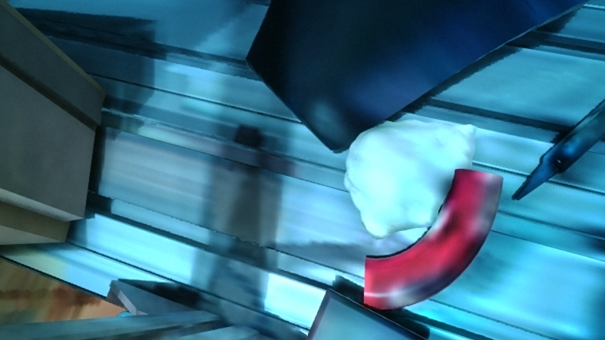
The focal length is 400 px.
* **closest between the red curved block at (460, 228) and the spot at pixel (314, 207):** red curved block at (460, 228)
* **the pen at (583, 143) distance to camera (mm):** 168
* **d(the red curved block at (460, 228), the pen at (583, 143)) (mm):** 63
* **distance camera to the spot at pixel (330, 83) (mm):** 168
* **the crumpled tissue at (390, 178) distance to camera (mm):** 162
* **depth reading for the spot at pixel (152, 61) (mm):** 225
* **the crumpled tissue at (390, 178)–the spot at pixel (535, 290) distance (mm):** 74
